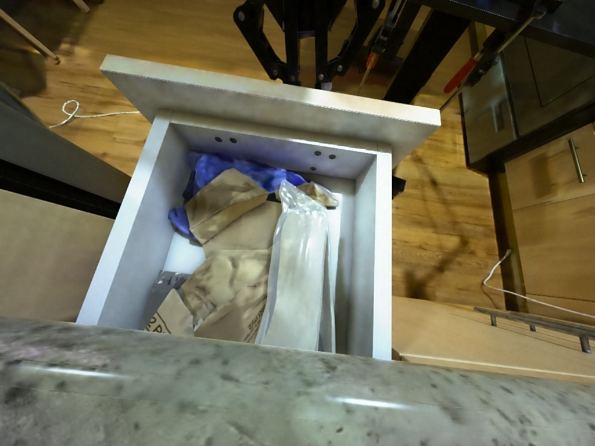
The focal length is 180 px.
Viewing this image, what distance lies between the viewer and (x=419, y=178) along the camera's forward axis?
1.081 meters

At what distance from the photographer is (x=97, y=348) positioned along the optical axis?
0.073m

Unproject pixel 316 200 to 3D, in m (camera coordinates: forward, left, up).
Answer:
(0.217, -0.023, 0.028)

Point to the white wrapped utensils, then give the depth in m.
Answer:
[301, 262], 0.173 m

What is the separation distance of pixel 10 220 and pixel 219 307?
15.0 centimetres

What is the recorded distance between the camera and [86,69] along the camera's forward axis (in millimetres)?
1105

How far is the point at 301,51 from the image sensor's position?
4.117 ft

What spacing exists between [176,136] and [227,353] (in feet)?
0.697

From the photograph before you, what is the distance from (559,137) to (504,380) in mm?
1389

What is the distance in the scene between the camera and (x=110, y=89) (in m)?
1.085

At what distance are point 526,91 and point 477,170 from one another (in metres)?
0.402

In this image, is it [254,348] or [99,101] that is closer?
[254,348]

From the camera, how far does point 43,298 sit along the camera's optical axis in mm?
139

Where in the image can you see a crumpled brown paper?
(230, 224)

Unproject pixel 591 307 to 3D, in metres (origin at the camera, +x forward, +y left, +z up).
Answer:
(0.664, -1.096, -0.315)

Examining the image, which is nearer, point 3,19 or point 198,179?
point 198,179

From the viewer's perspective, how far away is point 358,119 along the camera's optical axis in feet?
0.544

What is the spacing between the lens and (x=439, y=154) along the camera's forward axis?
3.713ft

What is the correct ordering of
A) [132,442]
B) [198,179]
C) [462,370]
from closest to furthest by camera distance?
[132,442], [462,370], [198,179]
